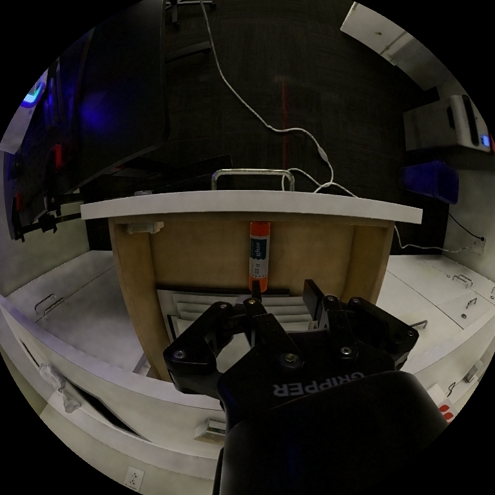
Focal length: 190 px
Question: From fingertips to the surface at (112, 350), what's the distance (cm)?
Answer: 39 centimetres

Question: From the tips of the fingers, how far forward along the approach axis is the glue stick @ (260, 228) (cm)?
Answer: 9 centimetres

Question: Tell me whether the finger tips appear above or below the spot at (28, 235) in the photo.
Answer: Below

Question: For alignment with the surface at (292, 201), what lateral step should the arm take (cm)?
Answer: Right 1 centimetre

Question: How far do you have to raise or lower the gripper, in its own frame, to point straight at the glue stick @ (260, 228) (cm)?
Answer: Up 4 centimetres

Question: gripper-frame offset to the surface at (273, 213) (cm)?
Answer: Left 1 centimetre, then up 7 centimetres, then forward 3 centimetres

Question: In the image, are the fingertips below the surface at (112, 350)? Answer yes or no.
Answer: No

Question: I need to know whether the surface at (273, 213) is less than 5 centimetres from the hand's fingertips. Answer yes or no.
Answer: No

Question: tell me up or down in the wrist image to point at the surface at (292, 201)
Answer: Up

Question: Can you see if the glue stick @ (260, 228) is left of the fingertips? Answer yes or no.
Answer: Yes

